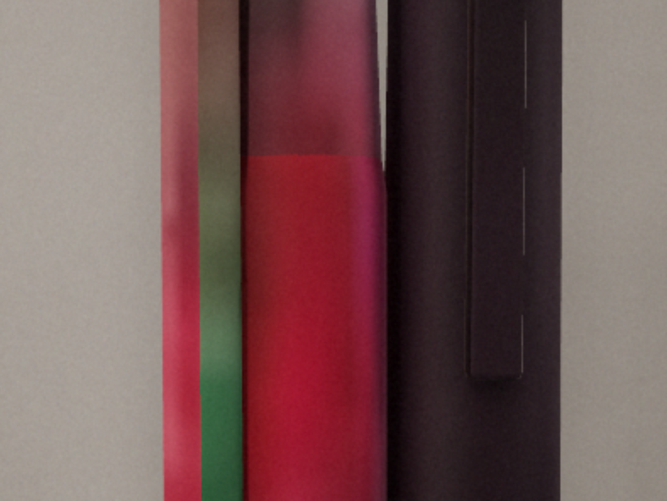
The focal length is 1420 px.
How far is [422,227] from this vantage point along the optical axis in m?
0.084

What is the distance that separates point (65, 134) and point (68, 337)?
0.80 inches

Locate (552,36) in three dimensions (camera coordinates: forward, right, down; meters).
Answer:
(0.085, 0.013, -0.013)

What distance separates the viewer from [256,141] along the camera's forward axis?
0.082 m

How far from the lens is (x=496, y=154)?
8.1cm

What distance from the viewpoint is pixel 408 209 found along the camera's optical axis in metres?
0.085

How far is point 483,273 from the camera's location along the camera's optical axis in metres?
0.081

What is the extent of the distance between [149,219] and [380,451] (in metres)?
0.063

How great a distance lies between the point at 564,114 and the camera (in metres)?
0.145

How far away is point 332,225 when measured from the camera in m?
0.082

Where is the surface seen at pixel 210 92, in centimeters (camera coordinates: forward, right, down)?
(8.0, -0.7, -0.9)

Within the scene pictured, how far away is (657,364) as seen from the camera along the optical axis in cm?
14.6

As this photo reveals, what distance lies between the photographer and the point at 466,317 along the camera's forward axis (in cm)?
8.2

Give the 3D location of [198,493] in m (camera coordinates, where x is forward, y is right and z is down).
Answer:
(0.080, -0.008, 0.014)
